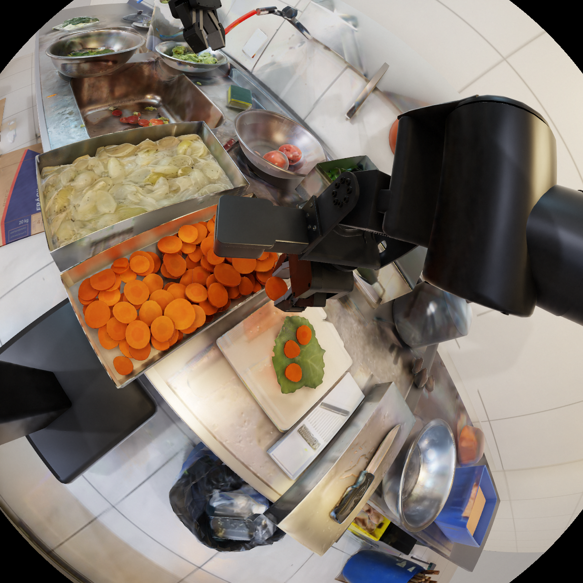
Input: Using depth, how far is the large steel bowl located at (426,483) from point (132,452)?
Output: 113.6 cm
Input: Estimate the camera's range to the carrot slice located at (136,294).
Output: 30.7 cm
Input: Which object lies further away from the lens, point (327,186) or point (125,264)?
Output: point (327,186)
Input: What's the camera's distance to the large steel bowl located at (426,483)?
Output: 51.1 cm
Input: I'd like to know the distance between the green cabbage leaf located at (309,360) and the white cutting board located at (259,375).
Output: 9.9 cm
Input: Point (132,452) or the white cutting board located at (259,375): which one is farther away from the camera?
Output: point (132,452)
